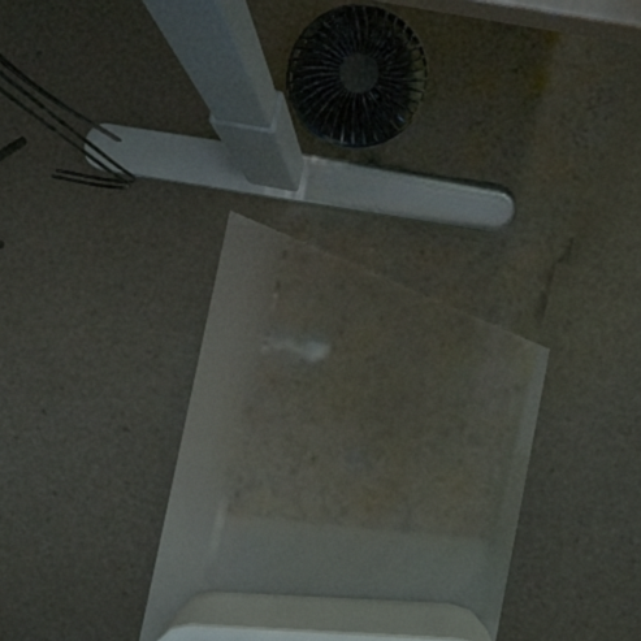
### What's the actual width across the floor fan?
About 0.7 feet

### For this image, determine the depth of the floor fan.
About 4.2 feet

